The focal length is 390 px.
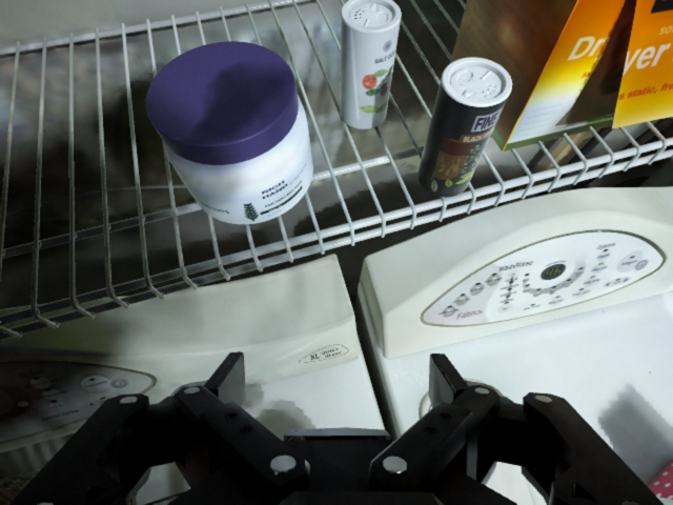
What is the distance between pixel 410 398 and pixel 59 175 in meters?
0.596

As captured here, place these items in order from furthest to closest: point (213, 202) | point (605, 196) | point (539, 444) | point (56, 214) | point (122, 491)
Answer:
1. point (56, 214)
2. point (605, 196)
3. point (213, 202)
4. point (539, 444)
5. point (122, 491)

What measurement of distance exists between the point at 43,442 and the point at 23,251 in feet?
1.182

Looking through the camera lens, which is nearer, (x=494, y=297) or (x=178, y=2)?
(x=178, y=2)

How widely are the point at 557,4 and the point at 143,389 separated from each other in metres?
0.548

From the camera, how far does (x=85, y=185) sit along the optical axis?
60.8 cm

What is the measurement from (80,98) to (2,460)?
46.7 centimetres

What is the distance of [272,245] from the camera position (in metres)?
0.290

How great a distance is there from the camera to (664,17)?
0.236 m

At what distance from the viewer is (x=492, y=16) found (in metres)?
0.290

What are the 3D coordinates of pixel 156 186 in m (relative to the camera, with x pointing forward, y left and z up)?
(0.655, 0.301, 0.110)

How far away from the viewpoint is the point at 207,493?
3.63 inches

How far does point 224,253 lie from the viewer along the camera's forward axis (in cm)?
90.8

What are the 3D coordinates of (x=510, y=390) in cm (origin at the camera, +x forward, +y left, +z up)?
(53.7, -23.8, -18.9)

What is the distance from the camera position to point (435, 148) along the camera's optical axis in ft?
0.872

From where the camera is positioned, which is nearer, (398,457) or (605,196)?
(398,457)

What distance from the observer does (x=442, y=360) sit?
16.9 centimetres
